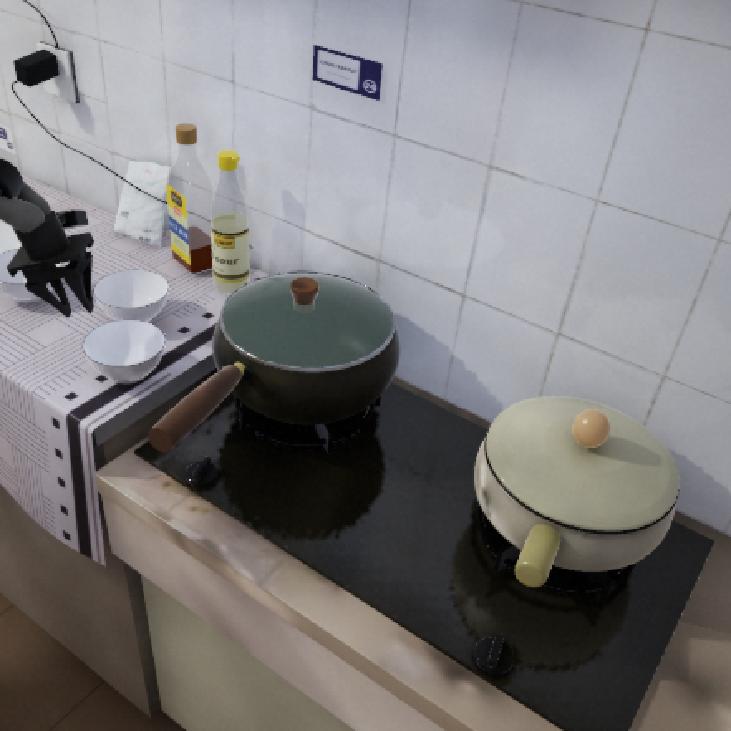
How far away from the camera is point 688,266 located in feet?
3.16

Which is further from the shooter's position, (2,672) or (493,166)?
(2,672)

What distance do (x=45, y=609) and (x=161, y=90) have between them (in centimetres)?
106.4

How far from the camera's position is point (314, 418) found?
107.7cm

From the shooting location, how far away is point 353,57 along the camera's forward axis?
1093 millimetres

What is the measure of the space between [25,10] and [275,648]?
3.932 feet

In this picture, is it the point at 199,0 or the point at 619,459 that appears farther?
the point at 199,0

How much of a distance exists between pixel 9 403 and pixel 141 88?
0.59 m

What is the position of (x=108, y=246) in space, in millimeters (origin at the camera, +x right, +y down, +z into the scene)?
(-473, -219, 1441)

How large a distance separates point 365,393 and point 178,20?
0.67 meters

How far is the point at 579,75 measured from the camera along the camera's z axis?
936 mm

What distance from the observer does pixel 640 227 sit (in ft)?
3.20

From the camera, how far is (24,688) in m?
1.58

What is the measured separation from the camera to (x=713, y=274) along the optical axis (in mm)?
950

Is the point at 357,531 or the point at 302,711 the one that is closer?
the point at 357,531

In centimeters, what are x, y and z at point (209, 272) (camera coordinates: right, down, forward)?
(-27.7, -16.5, 139.3)

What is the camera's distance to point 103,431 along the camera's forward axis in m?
1.08
